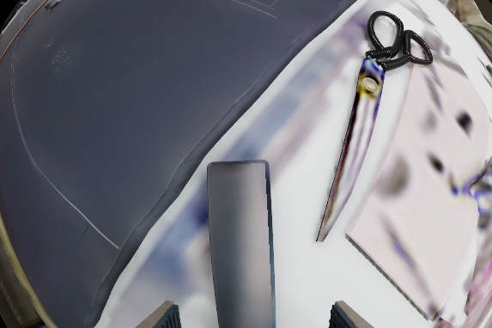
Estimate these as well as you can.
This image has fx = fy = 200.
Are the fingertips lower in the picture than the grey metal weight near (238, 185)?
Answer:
yes
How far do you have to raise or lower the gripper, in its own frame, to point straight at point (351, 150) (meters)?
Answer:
0.102 up
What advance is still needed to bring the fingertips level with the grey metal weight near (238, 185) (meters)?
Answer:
0.026
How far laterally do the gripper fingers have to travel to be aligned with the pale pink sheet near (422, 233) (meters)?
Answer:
0.162 to the right
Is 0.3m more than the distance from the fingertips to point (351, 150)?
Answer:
yes
